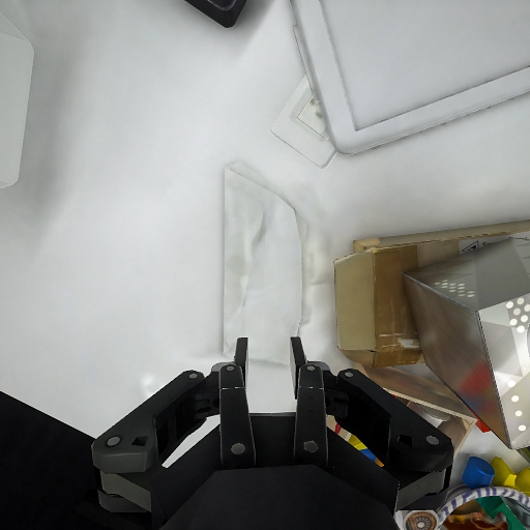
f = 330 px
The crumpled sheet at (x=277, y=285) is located 176 mm from the end effector's fingertips.
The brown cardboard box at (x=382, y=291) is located 177 mm from the end effector's fingertips.
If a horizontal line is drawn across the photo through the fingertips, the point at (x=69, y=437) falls below it.
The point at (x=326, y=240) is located 198 mm from the end effector's fingertips.
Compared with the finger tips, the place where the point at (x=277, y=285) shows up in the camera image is higher.
